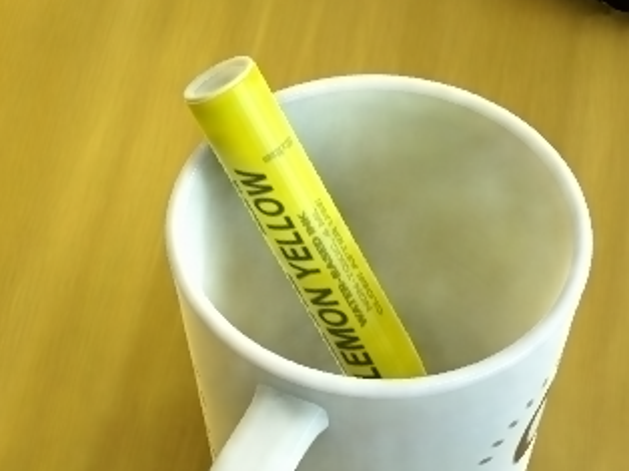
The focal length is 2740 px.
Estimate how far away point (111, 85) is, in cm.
78.1
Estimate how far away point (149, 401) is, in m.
0.701
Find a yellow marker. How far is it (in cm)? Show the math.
Location: (245, 129)
Edges: (272, 248), (338, 210)
Size in the image = √((338 − 272)² + (248 − 210)²) = 76 px
True size ≈ 1.8 cm
Depth = focal length × true size / size in the image = 2740 × 1.8 / 76 = 64.9 cm
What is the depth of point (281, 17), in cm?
79.7
